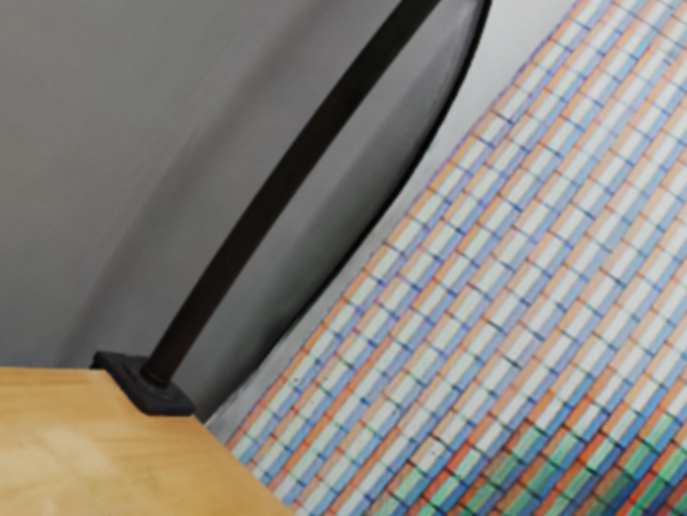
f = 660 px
I need the actual distance from the spot at pixel 412,57 to the spot at pixel 535,91, not the on-screen one. Looks like 6.7 inches.
Quick sanity check: the spot at pixel 252,180 more than 10 inches out from the camera? Return a boolean. true
Distance from camera: which is greater, the spot at pixel 626,441 or the spot at pixel 412,57? Looks like the spot at pixel 412,57.
How far apart are the spot at pixel 651,355 and the spot at pixel 626,441 in real space, point to point? 4.3 inches
Distance from the spot at pixel 437,122 to the spot at pixel 143,468? Somewhere around 26.7 inches.
